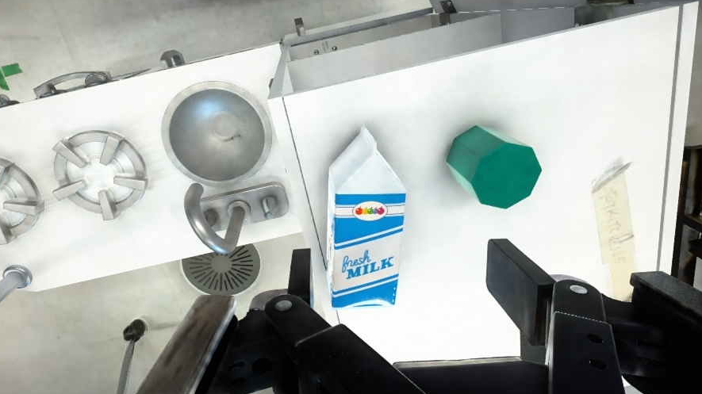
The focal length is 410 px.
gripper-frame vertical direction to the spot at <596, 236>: Down
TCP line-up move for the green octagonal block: Right: 0.07 m, up: 0.02 m
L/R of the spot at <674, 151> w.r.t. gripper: Right
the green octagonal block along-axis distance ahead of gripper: 0.06 m
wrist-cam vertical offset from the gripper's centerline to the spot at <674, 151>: Up: 0.02 m
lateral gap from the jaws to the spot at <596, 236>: Right: 0.17 m
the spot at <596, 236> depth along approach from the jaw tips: 0.11 m
